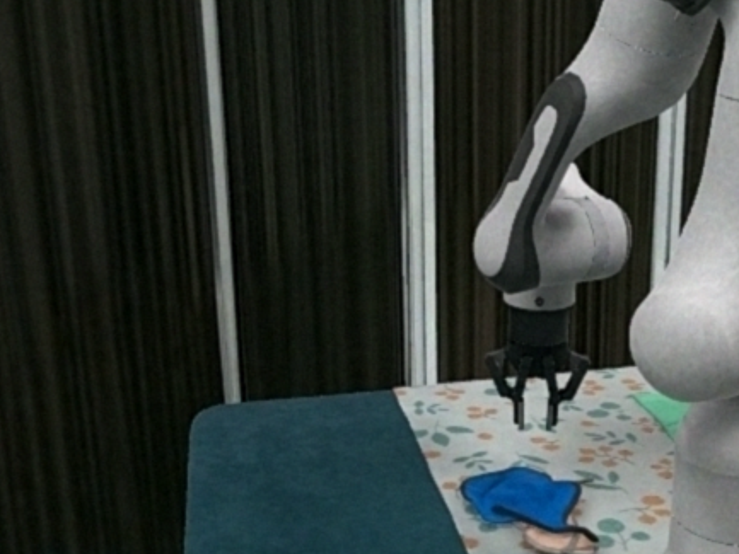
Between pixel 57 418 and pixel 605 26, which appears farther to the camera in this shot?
pixel 57 418

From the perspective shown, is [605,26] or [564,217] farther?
[564,217]

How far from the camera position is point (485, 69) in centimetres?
176.0

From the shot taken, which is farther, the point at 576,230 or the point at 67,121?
the point at 67,121

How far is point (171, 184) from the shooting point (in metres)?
1.92

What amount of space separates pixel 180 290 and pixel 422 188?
0.57 metres

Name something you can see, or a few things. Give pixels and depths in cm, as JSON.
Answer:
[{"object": "blue cloth", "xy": [494, 503], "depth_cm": 121.6}, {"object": "pink cloth", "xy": [557, 548], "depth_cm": 110.6}]

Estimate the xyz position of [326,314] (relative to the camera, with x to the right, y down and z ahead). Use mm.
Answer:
(-83, 73, 1898)

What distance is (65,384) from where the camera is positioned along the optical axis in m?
1.93

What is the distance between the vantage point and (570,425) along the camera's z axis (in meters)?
1.46

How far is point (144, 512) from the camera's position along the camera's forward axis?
2.06 m

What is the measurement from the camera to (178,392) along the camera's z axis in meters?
2.03

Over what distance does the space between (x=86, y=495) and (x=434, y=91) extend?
1078 mm

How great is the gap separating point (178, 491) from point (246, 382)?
0.28 metres

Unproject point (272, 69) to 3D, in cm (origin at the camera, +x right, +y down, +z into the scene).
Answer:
(-18.4, -39.3, 183.6)

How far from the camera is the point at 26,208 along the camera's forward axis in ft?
5.96

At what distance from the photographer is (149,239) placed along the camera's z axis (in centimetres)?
192.9

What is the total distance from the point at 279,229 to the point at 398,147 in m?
0.34
